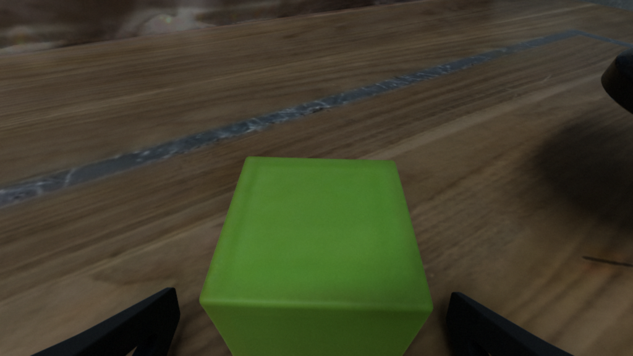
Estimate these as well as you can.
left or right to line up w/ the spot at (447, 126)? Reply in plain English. To bring the tool in line with the spot at (447, 126), nudge it right.
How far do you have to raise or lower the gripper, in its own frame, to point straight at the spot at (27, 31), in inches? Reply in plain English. The up/down move of the end effector in its own frame that lines it up with the spot at (27, 31) is 4.8 in up.
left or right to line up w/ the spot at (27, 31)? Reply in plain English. To bring the tool in line with the spot at (27, 31), nudge it left.
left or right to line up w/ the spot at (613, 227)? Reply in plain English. To bring the tool in line with the spot at (613, 227), nudge it right.
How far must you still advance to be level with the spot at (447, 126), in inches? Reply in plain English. The axial distance from the jaws to the spot at (447, 126) is 5.4 in.
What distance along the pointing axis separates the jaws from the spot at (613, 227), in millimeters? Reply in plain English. Along where the gripper points, the separation between its tips and the spot at (613, 227) is 50 mm.
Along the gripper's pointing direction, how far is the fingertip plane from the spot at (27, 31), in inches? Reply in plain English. Along where the gripper points, the separation between its tips and the spot at (27, 31) is 10.4 in.
